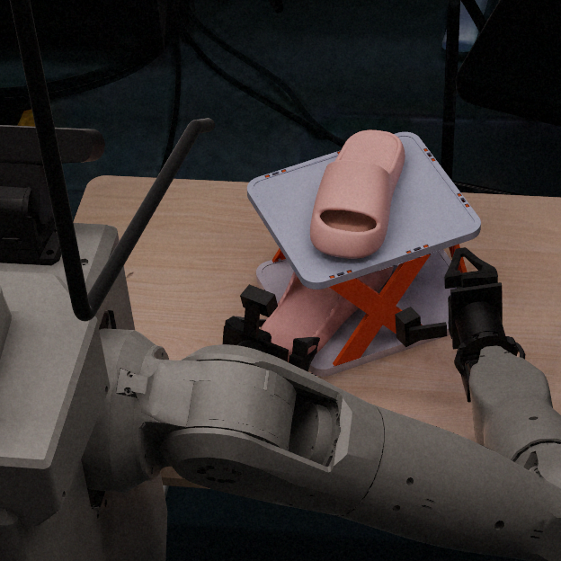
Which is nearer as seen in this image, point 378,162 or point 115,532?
point 115,532

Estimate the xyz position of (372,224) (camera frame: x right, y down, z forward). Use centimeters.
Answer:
(12.3, -7.5, 288.6)

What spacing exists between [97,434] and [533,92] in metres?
1.784

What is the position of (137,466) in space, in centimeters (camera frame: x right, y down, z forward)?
(-13.4, 17.4, 202.4)

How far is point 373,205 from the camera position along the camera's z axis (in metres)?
2.854

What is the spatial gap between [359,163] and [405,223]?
105 millimetres

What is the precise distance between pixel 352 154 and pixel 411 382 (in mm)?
327

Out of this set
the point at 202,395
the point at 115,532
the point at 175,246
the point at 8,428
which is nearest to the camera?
the point at 8,428

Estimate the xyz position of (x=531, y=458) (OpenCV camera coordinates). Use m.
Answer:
(0.270, 0.191, 2.328)

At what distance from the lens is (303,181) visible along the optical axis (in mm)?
2990

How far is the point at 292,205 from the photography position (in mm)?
2953

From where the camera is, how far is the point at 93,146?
200.7cm

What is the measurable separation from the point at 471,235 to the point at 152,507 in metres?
0.766

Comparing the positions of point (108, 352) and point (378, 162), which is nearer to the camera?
point (108, 352)

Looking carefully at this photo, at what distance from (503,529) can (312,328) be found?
87.8 centimetres

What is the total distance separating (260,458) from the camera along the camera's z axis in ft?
6.549

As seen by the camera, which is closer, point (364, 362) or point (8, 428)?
point (8, 428)

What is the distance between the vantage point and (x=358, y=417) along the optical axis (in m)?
2.056

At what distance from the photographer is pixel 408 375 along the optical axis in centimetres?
293.6

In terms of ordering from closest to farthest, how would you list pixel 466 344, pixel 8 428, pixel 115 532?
pixel 8 428, pixel 115 532, pixel 466 344

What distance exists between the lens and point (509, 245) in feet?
10.211

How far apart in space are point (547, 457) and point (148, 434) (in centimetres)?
48.3

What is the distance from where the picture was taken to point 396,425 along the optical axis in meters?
2.083
